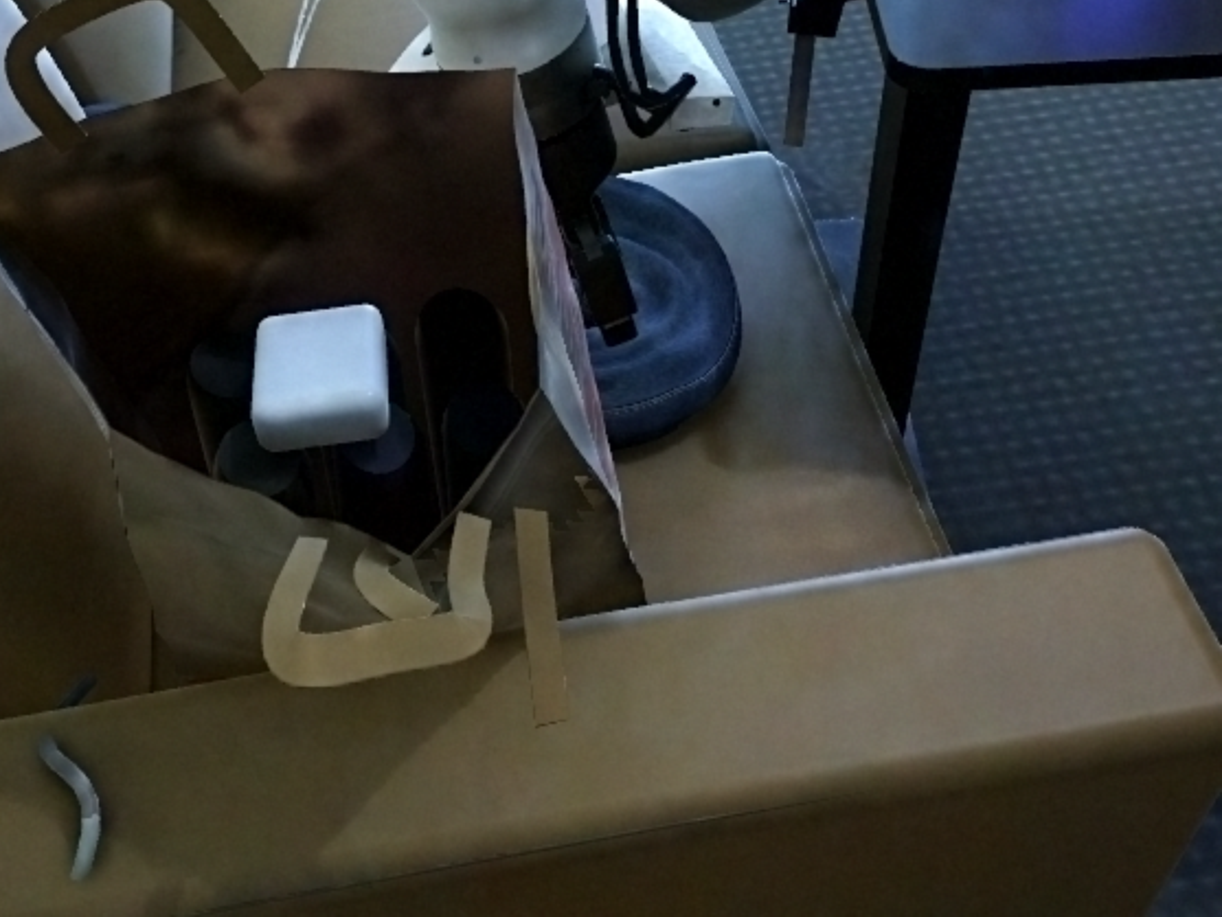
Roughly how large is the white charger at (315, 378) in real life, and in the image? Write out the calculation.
True size ≈ 6.1 cm
Endpoints: (252, 387), (388, 369)
Size in the image = sqrt((388 - 252)^2 + (387 - 369)^2) = 137 px
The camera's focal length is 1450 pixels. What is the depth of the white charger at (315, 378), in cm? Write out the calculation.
Depth = focal length * true size / size in the image = 1450 * 6.1 / 137 = 64.6 cm
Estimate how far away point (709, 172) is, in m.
1.181
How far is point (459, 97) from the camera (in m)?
0.641
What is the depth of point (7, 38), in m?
0.926
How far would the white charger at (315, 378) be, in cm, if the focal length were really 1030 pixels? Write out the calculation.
Depth = focal length * true size / size in the image = 1030 * 6.1 / 137 = 45.9 cm
